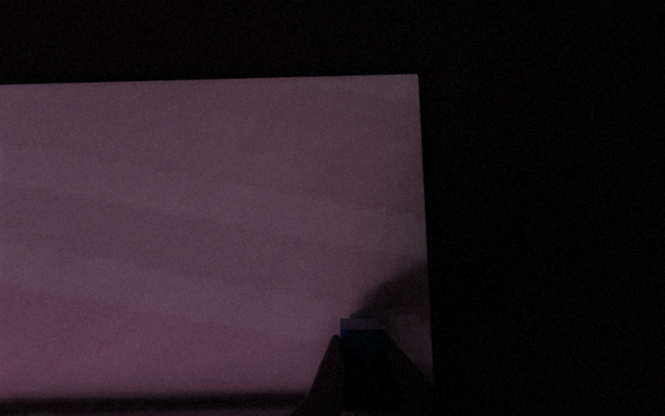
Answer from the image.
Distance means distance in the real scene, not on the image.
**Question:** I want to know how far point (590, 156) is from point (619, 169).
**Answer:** Around 1.1 centimetres.

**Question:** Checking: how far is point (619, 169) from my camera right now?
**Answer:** It's about 14.7 centimetres away.

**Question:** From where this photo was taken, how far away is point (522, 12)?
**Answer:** 15.3 centimetres.

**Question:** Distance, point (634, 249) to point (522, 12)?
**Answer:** My estimate is 9.7 centimetres.

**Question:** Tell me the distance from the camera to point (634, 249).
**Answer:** Maybe 14.4 centimetres.

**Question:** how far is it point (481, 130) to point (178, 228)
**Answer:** They're about 11.4 centimetres apart.

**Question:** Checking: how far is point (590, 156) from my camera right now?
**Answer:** Approximately 14.7 centimetres.

